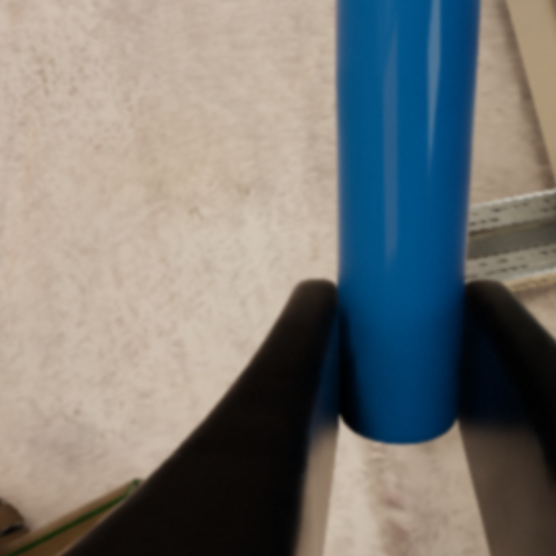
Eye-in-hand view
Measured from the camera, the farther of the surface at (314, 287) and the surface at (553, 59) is the surface at (553, 59).
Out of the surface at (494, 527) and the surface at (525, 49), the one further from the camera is the surface at (525, 49).
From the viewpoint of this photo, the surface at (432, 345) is 8.5 cm away.
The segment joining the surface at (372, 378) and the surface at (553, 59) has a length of 12.1 cm.
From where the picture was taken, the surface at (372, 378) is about 8.8 cm away.
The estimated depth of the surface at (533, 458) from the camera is 6.1 cm.
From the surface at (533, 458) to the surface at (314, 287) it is 3.9 cm.
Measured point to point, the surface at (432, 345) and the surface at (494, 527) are 2.4 cm apart.
